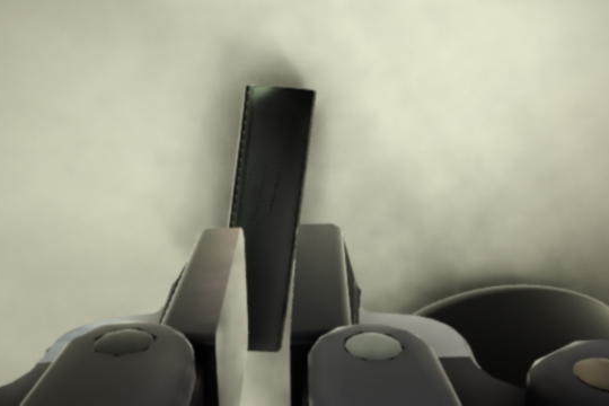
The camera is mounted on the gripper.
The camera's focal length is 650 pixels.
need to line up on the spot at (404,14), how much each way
1.3 inches right, then 1.8 inches up

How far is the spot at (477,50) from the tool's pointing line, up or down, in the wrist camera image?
1.4 inches up

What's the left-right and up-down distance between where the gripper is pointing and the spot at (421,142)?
1.6 inches right, then 0.4 inches up

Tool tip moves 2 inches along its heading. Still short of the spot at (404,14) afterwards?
yes

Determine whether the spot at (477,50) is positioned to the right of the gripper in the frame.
yes

